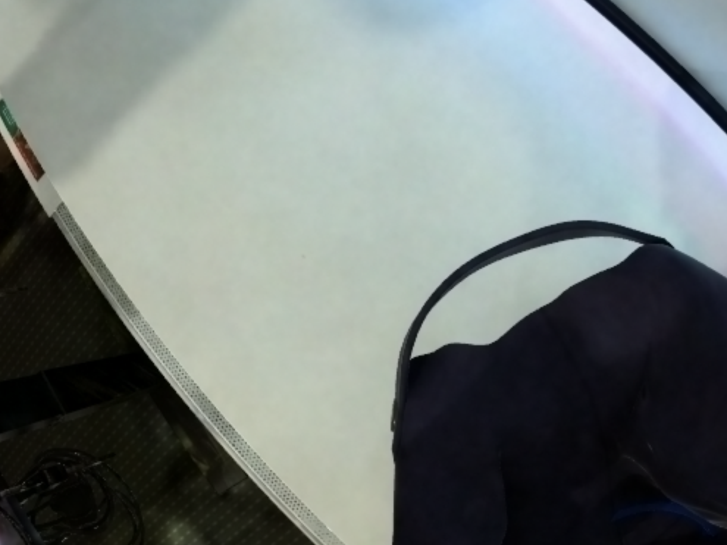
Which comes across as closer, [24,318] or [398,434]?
[398,434]

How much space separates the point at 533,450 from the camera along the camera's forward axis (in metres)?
0.167

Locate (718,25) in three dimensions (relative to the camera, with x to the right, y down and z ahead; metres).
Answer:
(0.207, -0.147, 0.262)

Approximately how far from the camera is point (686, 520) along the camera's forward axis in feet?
0.575

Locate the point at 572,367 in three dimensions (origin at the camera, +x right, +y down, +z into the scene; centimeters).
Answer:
(6.3, 3.0, 16.2)

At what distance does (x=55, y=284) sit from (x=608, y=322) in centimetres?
145.2

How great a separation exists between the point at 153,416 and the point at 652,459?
4.259ft

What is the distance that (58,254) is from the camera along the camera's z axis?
131.3cm

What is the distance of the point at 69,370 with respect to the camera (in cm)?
86.4

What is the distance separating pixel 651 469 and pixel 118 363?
1.041 metres

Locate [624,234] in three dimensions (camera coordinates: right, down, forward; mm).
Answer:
(80, -12, 159)

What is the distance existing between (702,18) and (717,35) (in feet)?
0.047

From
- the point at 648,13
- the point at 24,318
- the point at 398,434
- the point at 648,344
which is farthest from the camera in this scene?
the point at 24,318

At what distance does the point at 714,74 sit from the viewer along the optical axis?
0.301 meters

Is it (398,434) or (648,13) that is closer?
(398,434)

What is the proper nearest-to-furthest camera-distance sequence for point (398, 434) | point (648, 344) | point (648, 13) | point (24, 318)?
point (648, 344) < point (398, 434) < point (648, 13) < point (24, 318)

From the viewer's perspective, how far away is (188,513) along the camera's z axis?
1249 millimetres

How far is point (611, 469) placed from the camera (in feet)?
0.566

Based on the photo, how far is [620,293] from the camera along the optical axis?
0.151 meters

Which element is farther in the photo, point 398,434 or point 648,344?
point 398,434

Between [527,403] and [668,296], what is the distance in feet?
0.175

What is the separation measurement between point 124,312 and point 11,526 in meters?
0.286

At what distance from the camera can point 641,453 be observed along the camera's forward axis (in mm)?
152
